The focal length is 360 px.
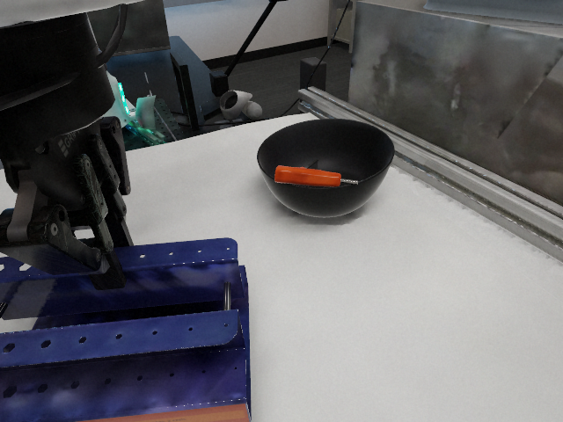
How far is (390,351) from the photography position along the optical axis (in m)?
0.313

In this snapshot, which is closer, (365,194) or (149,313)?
(149,313)

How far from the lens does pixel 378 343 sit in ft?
1.046

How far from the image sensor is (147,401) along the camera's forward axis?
231 mm

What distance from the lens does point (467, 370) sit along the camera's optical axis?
297mm

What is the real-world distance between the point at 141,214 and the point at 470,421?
0.413 meters

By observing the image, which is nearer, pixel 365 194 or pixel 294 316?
pixel 294 316

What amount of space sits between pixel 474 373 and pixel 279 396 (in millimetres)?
160

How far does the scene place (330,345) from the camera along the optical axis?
1.044 feet

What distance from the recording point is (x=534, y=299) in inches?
13.82

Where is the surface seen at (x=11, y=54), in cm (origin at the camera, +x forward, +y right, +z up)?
(15.0, -11.2, 6.5)

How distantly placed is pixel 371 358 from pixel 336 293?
0.074 meters

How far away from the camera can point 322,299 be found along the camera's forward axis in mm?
358

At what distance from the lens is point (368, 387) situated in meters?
0.289

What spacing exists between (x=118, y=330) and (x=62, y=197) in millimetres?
86

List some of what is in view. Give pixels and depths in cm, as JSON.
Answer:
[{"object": "white rounded gadget", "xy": [230, 104], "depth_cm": 87.9}]

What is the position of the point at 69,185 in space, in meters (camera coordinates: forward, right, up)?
(0.198, -0.116, 0.014)

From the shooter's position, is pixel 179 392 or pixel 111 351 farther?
pixel 179 392
